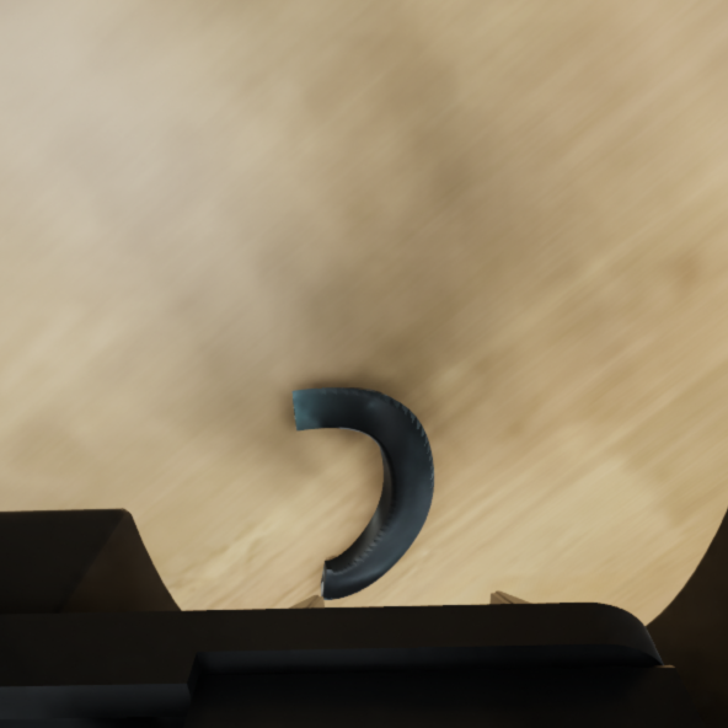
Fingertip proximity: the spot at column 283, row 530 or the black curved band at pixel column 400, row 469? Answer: black curved band at pixel column 400, row 469
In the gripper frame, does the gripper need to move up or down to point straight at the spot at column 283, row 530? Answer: down
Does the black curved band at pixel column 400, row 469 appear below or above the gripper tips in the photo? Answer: above
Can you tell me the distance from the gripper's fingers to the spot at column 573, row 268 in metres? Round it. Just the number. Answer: 0.11
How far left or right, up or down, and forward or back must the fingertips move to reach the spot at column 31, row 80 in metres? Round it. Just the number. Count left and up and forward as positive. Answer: (+0.09, +0.12, +0.03)
